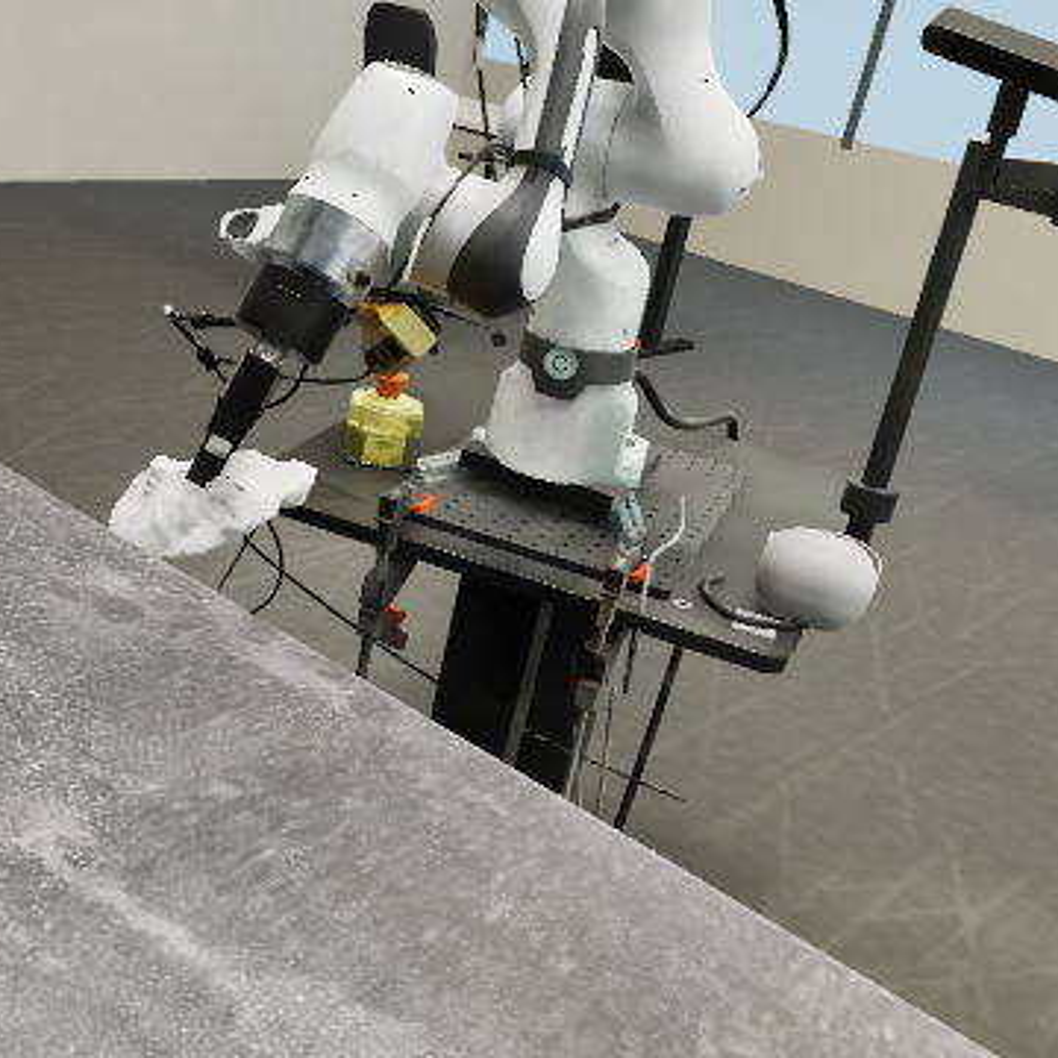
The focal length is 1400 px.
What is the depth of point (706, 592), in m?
1.341
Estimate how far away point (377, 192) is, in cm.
102.1
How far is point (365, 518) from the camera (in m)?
1.406
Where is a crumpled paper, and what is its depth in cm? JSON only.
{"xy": [236, 509], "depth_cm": 100.4}
